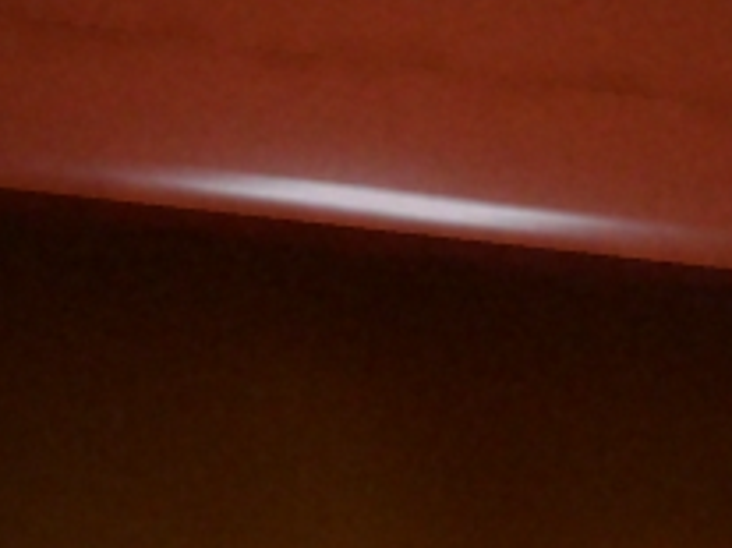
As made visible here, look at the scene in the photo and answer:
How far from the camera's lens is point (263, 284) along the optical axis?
12.1cm

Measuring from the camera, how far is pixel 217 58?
117mm

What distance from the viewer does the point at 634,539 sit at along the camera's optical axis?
0.171 meters

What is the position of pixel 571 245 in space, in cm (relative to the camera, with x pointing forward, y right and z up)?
(11.9, 1.3, 0.2)

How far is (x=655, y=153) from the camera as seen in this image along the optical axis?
0.123m

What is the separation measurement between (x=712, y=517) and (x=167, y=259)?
69mm

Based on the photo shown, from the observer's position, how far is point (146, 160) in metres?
0.113

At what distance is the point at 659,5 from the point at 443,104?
0.72 inches

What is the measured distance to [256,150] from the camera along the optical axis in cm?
11.6

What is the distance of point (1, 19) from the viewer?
11.4 cm

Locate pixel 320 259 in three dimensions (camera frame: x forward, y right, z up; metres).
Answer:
(0.117, -0.003, 0.001)

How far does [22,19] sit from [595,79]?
0.038m

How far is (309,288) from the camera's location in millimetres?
121

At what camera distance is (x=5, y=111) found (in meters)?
0.112

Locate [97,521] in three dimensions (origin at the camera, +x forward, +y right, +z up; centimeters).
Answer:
(16.6, -2.5, -2.3)
